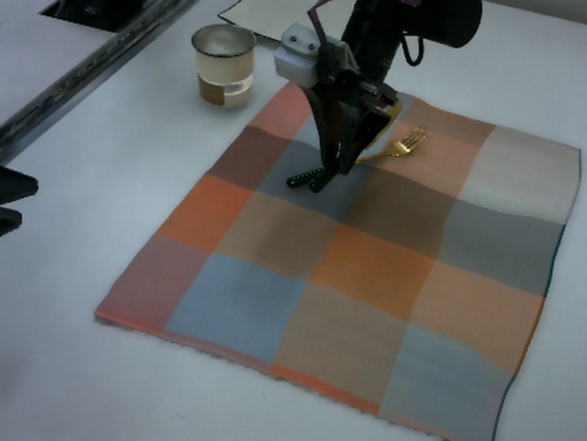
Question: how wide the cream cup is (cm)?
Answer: 7.2 centimeters

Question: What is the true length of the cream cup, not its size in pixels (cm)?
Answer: 10.6 centimeters

